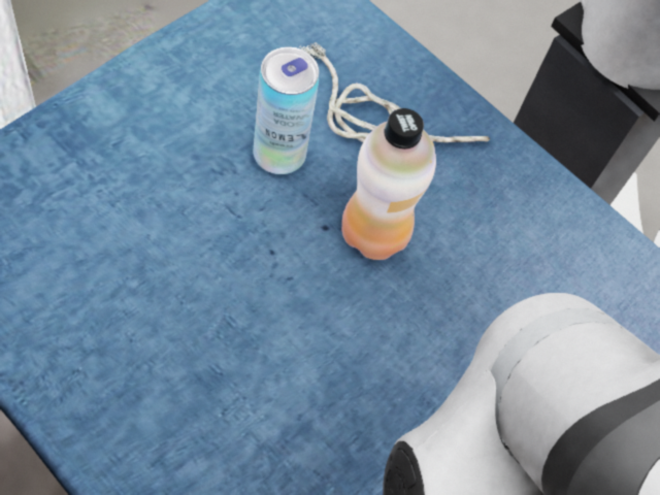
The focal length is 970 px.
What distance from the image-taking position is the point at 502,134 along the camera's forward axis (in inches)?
42.41

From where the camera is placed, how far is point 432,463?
534 millimetres

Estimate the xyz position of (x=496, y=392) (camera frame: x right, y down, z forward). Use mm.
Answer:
(92, 80, 536)

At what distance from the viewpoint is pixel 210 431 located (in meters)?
0.88

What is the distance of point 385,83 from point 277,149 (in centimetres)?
18.9

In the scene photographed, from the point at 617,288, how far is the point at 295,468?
386 millimetres

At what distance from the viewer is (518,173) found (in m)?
1.05

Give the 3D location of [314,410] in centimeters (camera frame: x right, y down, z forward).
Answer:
(-1.5, 15.2, 89.9)

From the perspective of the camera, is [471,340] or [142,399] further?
[471,340]

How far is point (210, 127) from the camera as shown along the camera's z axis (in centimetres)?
103.6

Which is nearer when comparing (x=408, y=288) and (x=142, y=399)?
(x=142, y=399)

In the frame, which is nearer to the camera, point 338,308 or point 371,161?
point 371,161

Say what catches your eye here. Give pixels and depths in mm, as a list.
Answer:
- light blue drink can (276, 75): 904 mm
- drink bottle (384, 210): 894 mm
- knotted rope (337, 111): 1040 mm

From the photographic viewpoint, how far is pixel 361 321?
949mm

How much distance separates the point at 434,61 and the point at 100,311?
0.48 meters

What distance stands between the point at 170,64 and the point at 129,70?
46 mm

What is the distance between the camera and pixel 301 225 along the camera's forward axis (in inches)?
39.05

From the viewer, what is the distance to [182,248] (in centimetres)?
96.4
